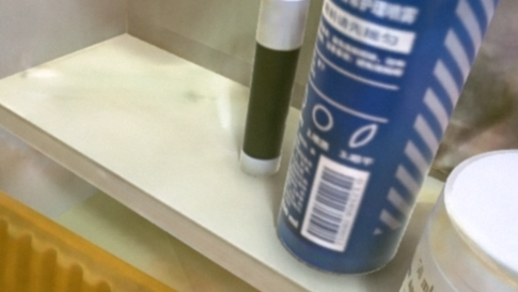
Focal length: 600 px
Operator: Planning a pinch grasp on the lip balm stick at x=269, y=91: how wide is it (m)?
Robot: 0.015m wide.
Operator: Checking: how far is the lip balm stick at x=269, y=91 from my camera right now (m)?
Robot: Estimated at 0.208m.
